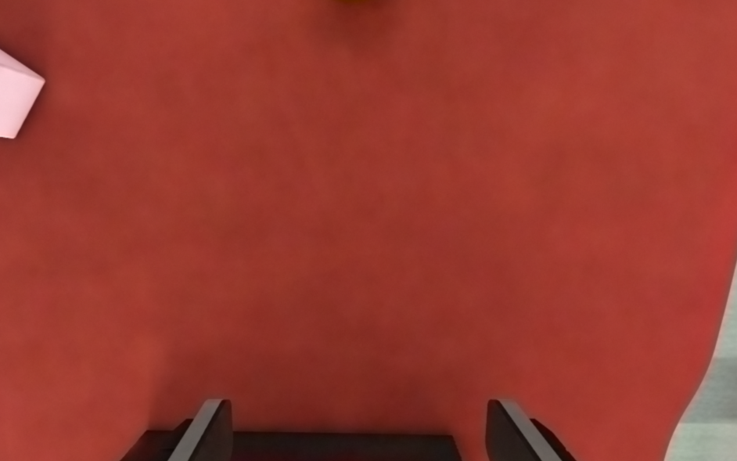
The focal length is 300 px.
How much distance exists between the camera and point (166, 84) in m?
0.194

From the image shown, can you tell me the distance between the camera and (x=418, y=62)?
20.8cm

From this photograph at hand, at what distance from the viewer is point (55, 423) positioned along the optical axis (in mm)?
226

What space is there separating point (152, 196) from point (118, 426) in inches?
7.57

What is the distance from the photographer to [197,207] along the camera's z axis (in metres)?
0.210

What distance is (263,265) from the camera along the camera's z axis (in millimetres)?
221

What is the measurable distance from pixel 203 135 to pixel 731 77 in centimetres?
37.4

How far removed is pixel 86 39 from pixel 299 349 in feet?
0.889

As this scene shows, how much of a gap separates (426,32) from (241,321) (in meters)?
0.250

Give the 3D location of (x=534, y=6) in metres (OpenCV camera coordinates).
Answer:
(0.111, -0.154, 0.209)

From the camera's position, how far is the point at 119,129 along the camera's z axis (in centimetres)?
19.6

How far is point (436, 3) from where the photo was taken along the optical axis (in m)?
0.203

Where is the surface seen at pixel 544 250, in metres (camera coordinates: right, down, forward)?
(0.129, 0.013, 0.238)

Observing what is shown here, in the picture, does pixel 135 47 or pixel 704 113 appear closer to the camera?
pixel 135 47

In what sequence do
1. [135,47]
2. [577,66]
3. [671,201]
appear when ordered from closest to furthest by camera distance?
[135,47] < [577,66] < [671,201]

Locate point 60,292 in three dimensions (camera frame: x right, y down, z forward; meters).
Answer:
(-0.240, 0.046, 0.210)

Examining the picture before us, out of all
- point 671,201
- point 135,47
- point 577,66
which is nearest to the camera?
point 135,47

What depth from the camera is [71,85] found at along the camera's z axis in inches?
7.40

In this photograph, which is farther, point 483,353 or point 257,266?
point 483,353

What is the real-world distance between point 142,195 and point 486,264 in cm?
26.2

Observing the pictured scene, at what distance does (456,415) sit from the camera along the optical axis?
25.5cm

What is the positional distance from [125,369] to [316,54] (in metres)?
0.283
